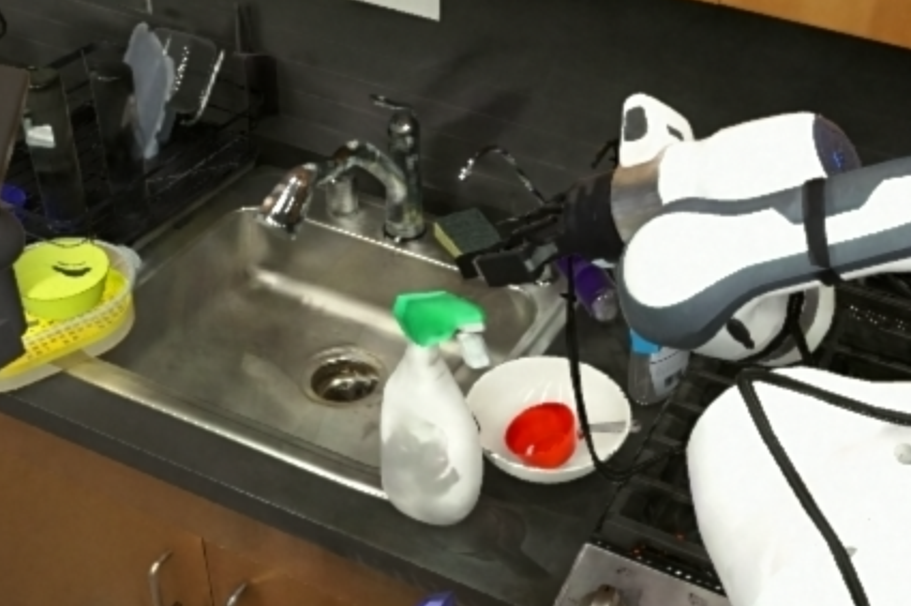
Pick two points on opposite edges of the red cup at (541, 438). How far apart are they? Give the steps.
Actual size ≈ 8.1 cm
Edge pixels: (520, 460), (572, 409)
Apparent size = √((572 - 520)² + (460 - 409)²) = 73 px
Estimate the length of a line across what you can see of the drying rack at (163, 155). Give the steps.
Actual size ≈ 38.6 cm
Edge pixels: (15, 186), (276, 81)
Apparent size = √((276 - 15)² + (186 - 81)²) = 281 px
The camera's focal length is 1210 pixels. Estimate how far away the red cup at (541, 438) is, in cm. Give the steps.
Distance from the camera = focal length · actual size / apparent size = 1210 · 8.1 / 73 = 134.3 cm
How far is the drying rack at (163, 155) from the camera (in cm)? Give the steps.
Distance from the camera = focal length · actual size / apparent size = 1210 · 38.6 / 281 = 166.2 cm
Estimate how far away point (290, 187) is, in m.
1.38
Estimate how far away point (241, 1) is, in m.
1.70
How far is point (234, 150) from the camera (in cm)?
177.9
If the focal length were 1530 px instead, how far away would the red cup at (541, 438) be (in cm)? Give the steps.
Distance from the camera = focal length · actual size / apparent size = 1530 · 8.1 / 73 = 169.8 cm
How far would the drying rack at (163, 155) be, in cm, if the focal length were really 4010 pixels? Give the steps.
Distance from the camera = focal length · actual size / apparent size = 4010 · 38.6 / 281 = 550.8 cm
